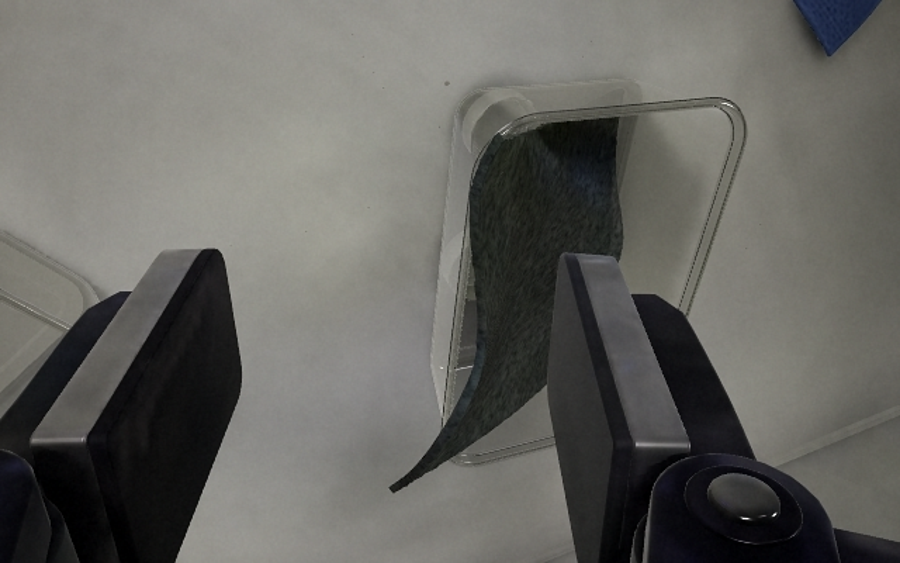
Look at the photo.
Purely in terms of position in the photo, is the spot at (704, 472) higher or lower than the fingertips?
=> lower
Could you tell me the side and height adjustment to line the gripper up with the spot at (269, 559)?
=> left by 8.9 cm, down by 27.6 cm
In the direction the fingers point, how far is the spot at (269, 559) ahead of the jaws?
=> 20.5 cm
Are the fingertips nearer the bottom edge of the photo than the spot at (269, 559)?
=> nope
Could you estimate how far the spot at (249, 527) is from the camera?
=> 39.1 cm
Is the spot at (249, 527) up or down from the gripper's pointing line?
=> down
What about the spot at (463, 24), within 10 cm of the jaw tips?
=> nope
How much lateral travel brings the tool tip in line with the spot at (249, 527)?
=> left by 9.4 cm
